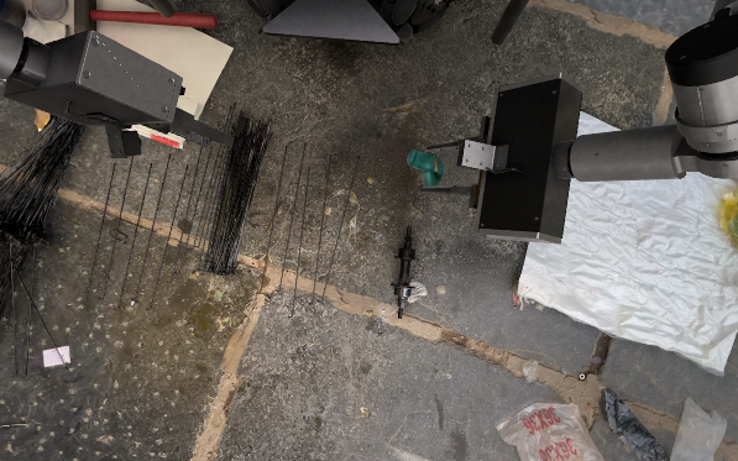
The distance between the lens and the red handled hammer near (82,4) is 74.7 cm.
In camera coordinates, the black plastic bag near (619,418) has a depth of 73.1 cm.
The vector from the clear plastic bag near (550,452) to the black spokes near (26,240) has a length of 92.2 cm.
The spot at (338,429) sits 74.4 cm from the camera.
The camera sees the clear plastic bag near (550,452) at a depth of 70.8 cm.
